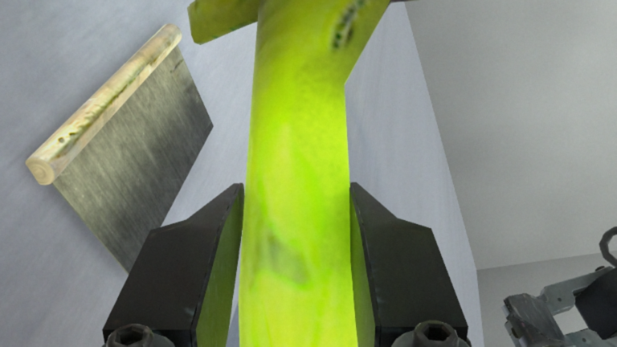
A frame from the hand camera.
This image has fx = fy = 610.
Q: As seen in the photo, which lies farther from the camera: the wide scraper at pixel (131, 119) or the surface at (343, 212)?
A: The wide scraper at pixel (131, 119) is more distant.
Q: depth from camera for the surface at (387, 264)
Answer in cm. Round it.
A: Estimated at 9 centimeters.
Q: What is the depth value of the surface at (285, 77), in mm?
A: 126 millimeters, roughly.
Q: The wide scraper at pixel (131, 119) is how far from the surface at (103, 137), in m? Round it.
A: 0.04 meters
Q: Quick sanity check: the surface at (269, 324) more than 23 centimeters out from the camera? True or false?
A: False
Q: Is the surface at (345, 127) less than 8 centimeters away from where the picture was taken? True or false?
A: False
